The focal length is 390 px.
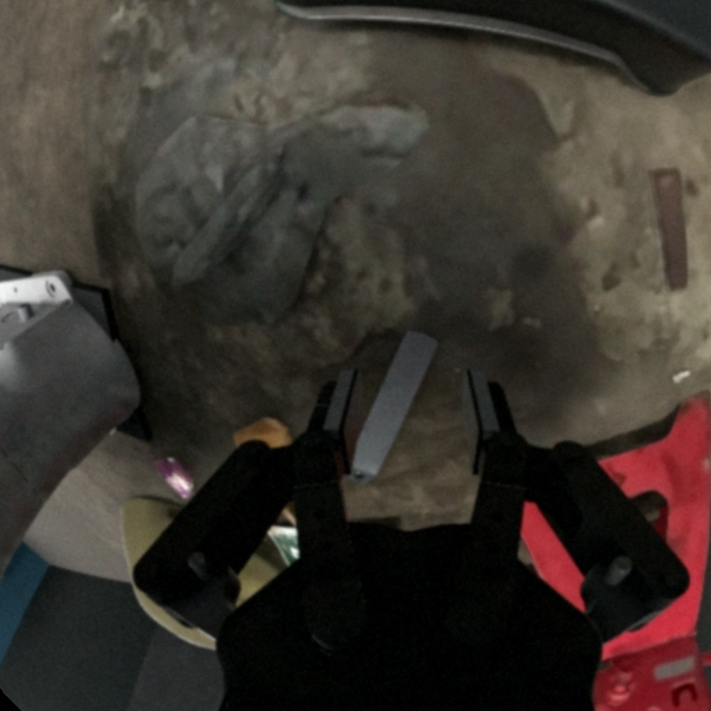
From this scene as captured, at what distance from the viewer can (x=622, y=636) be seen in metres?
0.17

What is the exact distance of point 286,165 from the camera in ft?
0.63

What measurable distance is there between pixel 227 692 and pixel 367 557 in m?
0.05

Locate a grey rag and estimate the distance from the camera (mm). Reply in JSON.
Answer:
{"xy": [218, 190], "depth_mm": 201}

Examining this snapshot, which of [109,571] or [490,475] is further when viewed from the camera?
[109,571]

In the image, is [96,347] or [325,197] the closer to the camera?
[325,197]

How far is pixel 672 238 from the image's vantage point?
0.545ft

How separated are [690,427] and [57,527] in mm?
1372

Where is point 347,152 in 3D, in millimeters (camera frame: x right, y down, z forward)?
(-7, -105, 183)

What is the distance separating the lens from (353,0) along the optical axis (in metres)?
0.12

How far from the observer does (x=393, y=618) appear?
0.07m

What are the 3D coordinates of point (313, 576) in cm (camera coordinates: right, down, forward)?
(-1.0, 4.6, 7.2)

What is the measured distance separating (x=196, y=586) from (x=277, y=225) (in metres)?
0.18

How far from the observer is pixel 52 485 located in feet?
0.77

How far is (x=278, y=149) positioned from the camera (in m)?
0.18

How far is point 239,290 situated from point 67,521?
0.96m

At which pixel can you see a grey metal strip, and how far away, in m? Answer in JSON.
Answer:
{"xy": [411, 357], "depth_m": 0.249}

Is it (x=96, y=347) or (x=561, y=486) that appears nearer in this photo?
(x=561, y=486)

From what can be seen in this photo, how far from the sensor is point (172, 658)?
1.933 ft
